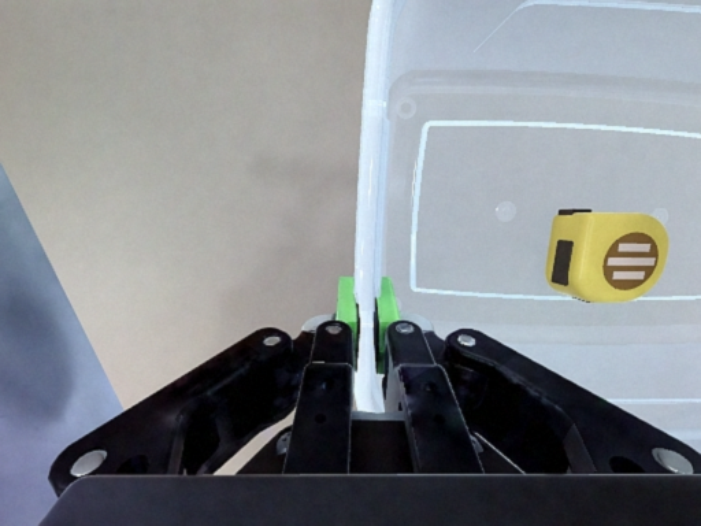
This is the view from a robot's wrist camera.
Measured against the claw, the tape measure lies right.
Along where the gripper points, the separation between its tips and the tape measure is 5.4 centimeters.
